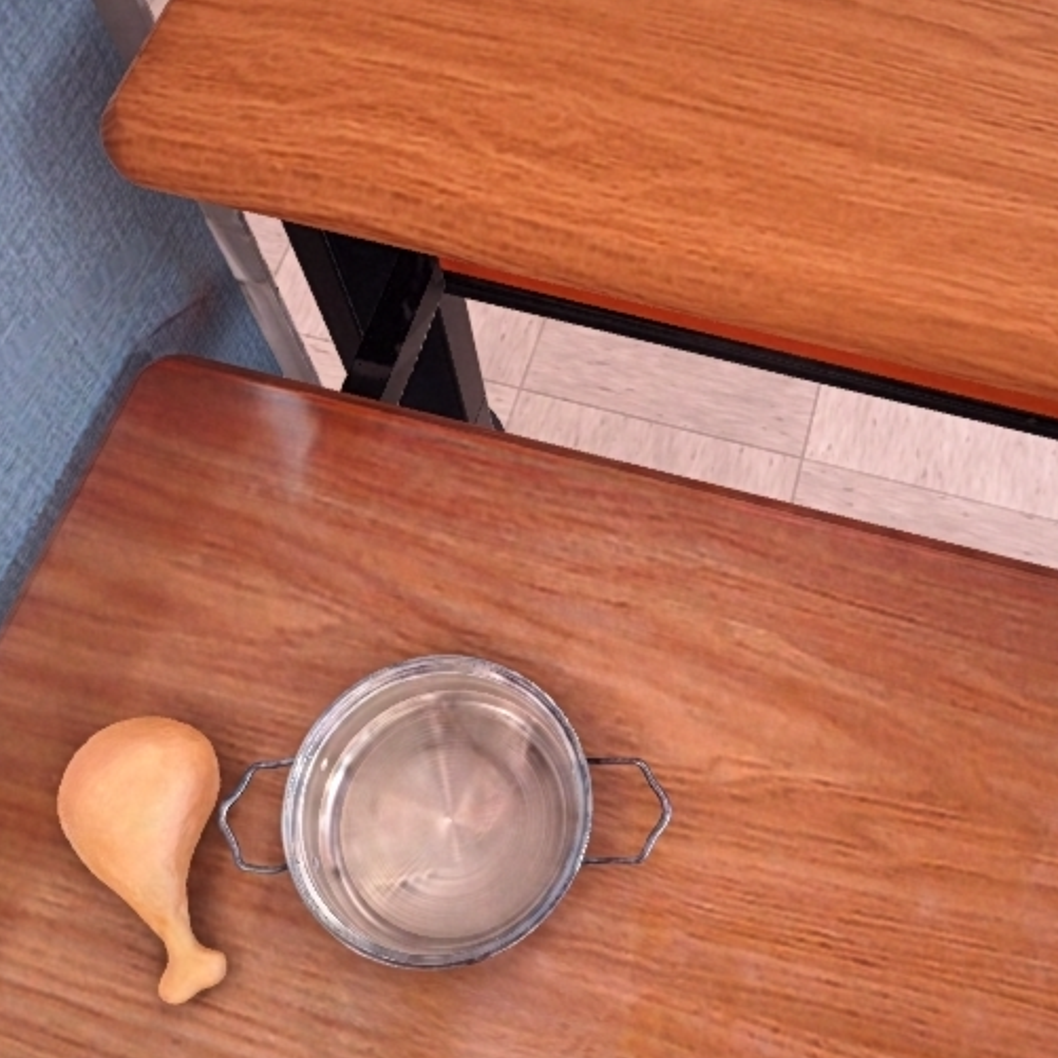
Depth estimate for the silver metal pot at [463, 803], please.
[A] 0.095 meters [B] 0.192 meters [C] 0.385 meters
[C]
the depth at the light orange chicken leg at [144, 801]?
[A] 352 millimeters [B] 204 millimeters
[A]
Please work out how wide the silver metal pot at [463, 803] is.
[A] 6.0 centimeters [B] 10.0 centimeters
[B]
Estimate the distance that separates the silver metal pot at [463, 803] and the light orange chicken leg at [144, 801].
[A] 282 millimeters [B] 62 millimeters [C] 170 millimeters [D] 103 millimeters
[D]
